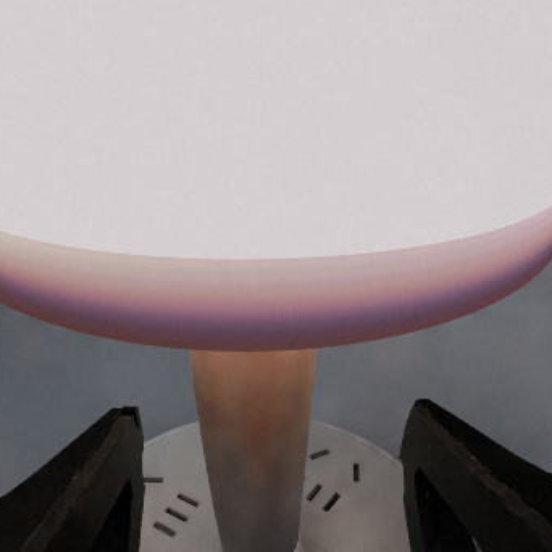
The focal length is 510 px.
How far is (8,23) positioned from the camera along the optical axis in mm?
27

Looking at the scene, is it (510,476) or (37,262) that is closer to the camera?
(37,262)

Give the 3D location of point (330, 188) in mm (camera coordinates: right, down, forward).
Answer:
(3, -5, 30)

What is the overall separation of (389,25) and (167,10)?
0.013m

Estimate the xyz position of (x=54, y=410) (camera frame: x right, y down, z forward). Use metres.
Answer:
(-0.099, 0.062, 0.209)

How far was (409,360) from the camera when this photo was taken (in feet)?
0.810

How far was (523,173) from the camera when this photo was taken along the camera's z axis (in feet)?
0.115

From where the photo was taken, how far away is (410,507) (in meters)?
0.089

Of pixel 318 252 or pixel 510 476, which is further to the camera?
pixel 510 476

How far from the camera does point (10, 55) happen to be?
0.028 metres

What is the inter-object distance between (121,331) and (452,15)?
0.030 metres

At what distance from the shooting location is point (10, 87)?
29 mm

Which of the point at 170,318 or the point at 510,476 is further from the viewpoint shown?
the point at 510,476

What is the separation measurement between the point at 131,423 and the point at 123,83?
0.241ft

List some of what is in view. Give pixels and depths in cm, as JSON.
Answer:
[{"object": "white table lamp", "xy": [204, 102], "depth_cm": 2.7}]

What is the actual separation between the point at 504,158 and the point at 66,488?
0.205 ft

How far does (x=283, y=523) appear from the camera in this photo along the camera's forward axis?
0.106 metres

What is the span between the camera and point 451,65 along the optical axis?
0.093 feet
